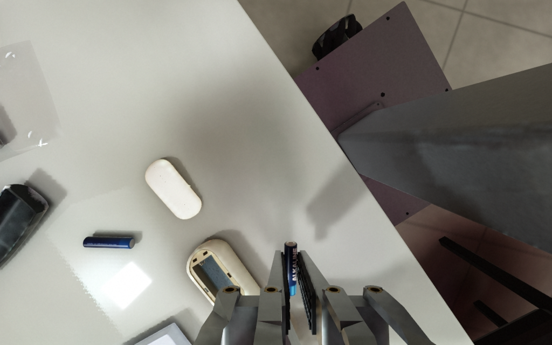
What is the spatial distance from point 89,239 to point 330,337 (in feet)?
0.748

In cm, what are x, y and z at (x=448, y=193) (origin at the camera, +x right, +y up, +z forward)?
(22.5, -2.8, 28.9)

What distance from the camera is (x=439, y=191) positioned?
30.6cm

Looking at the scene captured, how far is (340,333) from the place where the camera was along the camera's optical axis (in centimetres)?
9.2

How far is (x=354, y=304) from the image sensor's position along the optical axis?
0.095m

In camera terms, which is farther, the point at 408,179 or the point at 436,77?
the point at 436,77

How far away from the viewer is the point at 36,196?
202 mm

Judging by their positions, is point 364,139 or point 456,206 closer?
point 456,206

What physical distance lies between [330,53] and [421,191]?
0.460 meters

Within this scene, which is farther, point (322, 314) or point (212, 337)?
point (322, 314)

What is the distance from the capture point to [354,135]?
1.685 ft

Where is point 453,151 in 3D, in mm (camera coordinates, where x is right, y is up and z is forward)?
(185, 22, 232)

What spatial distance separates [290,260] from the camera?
0.171 meters

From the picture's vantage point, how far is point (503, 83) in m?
0.252

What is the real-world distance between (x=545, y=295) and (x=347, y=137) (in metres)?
0.759

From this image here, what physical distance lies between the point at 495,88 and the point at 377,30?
1.536 ft

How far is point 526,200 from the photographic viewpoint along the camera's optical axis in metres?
0.187
